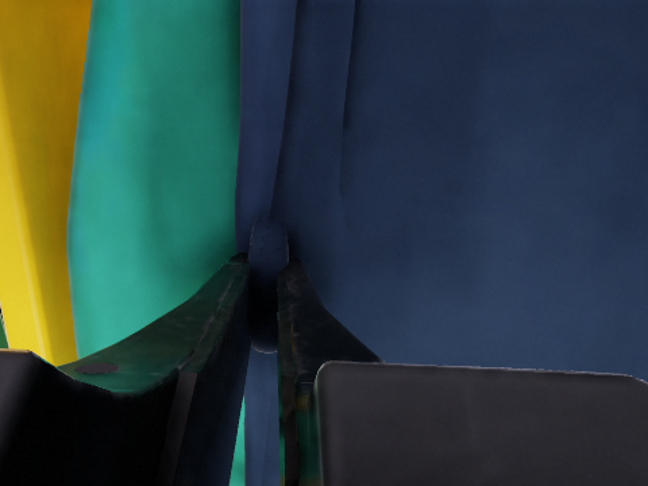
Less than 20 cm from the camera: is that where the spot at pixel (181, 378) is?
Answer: yes
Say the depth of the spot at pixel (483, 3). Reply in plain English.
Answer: Approximately 12.7 cm.
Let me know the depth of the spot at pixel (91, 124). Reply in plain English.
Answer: Somewhere near 14.4 cm.
